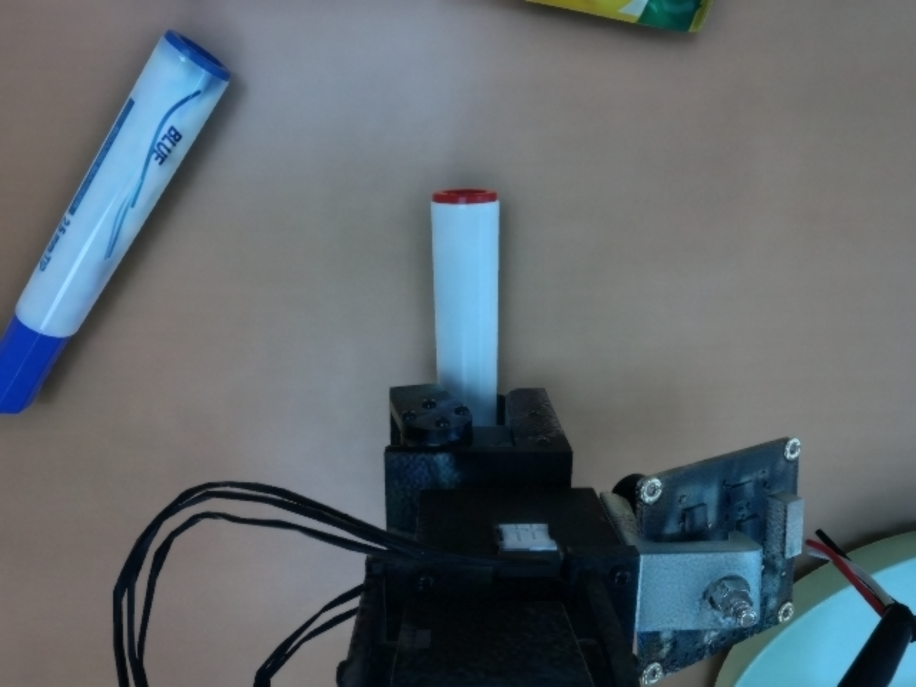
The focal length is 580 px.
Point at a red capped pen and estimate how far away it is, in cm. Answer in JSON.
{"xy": [452, 285], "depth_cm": 15.5}
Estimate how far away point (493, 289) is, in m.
0.159
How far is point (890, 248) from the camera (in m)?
0.184
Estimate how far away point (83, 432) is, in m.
0.200
